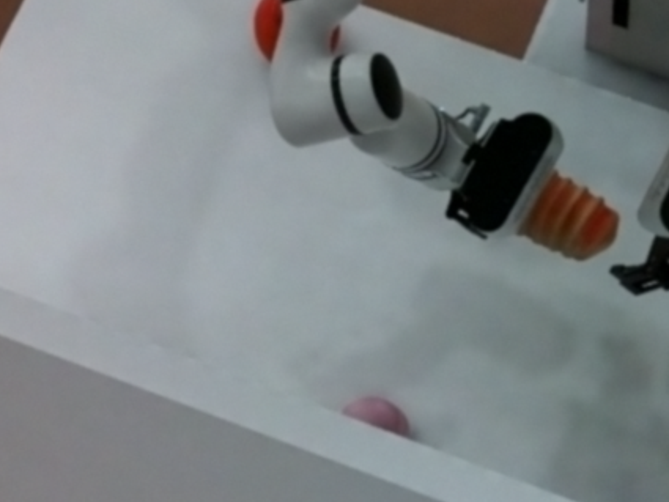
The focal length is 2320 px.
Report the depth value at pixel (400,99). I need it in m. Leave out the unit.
1.67

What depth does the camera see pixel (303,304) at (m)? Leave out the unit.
2.13

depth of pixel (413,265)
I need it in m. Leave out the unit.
2.13

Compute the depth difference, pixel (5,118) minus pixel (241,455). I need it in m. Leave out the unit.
1.44

